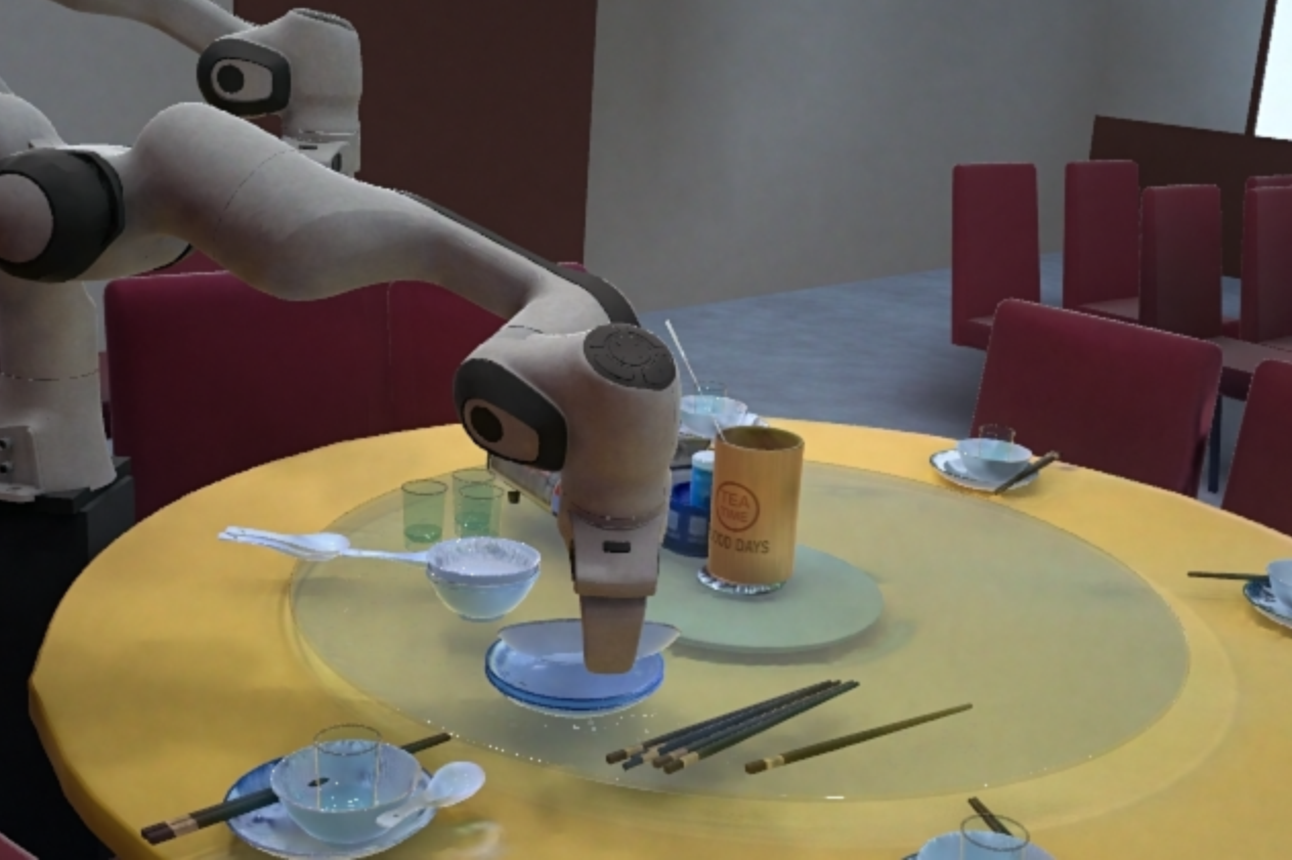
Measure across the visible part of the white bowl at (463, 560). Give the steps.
Real size ~ 11.0 cm
Edge pixels: (428, 561), (538, 561)
Apparent size = 538 - 428 = 110 px
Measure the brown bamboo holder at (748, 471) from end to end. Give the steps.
Real size ~ 18.2 cm
Edge pixels: (750, 583), (760, 426)
Apparent size = sqrt((760 - 750)**2 + (583 - 426)**2) = 157 px
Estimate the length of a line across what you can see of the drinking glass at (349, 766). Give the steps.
Real size ~ 4.7 cm
Edge pixels: (315, 766), (378, 766)
Apparent size = 378 - 315 = 63 px
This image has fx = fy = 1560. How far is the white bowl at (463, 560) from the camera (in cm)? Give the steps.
Depth = focal length * real size / apparent size = 1560 * 11.0 / 110 = 156.0 cm
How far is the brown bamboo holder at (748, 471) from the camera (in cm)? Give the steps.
Depth = focal length * real size / apparent size = 1560 * 18.2 / 157 = 180.8 cm
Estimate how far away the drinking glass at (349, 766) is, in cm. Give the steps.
Depth = focal length * real size / apparent size = 1560 * 4.7 / 63 = 116.4 cm
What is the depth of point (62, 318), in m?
1.834
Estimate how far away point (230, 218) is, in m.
1.193
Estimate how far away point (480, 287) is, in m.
1.284
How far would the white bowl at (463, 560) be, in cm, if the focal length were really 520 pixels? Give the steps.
Depth = focal length * real size / apparent size = 520 * 11.0 / 110 = 52.0 cm
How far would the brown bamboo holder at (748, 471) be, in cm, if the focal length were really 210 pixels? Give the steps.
Depth = focal length * real size / apparent size = 210 * 18.2 / 157 = 24.3 cm
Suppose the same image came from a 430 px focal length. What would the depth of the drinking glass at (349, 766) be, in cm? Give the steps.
Depth = focal length * real size / apparent size = 430 * 4.7 / 63 = 32.1 cm
